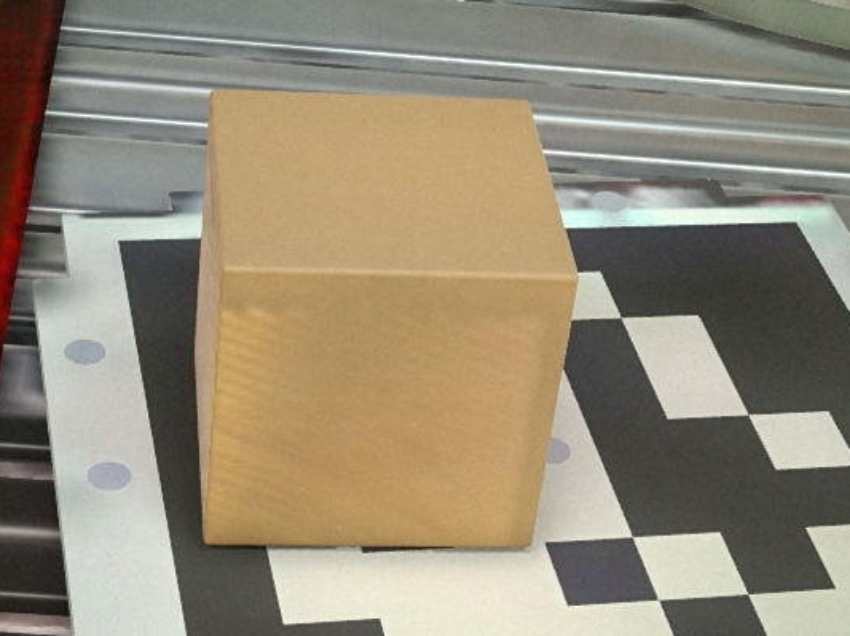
How much jaw opening does the small block require? Roughly is fine. Answer: 7cm
distance from camera to the small block? Roughly is fine. Answer: 38cm
